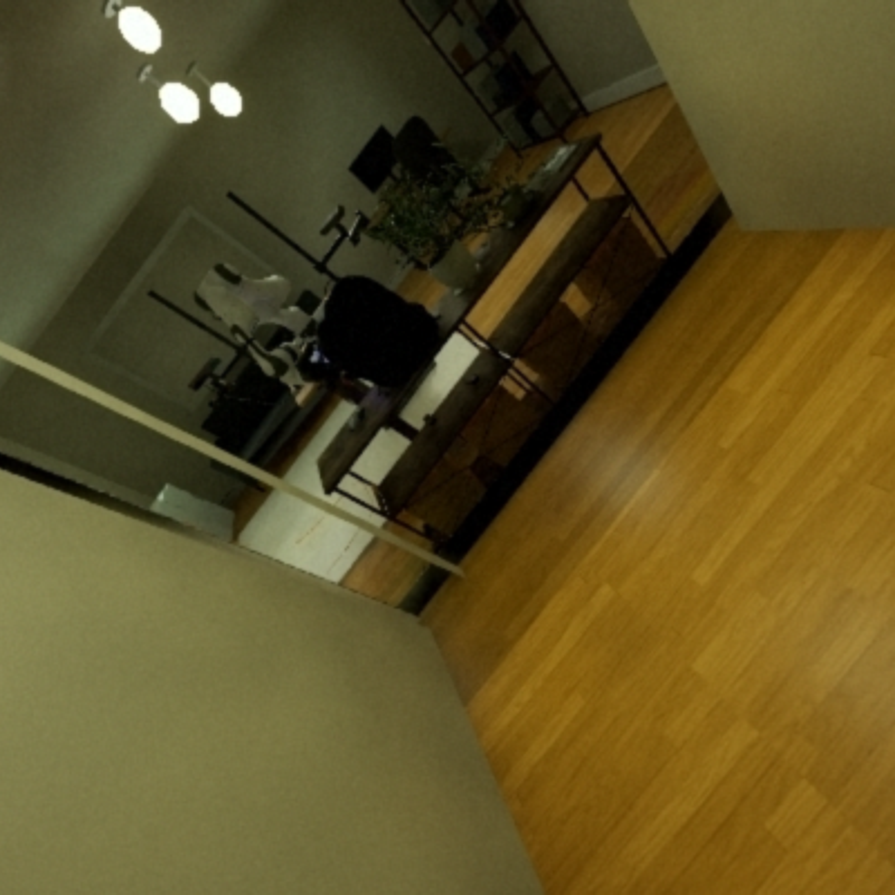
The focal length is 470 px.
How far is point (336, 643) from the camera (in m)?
1.64
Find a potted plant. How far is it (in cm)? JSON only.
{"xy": [513, 198], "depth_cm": 184.3}
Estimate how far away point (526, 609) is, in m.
1.88
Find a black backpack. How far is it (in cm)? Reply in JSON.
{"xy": [356, 321], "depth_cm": 169.4}
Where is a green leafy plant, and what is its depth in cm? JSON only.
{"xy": [455, 271], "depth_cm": 187.0}
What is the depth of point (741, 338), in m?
1.84
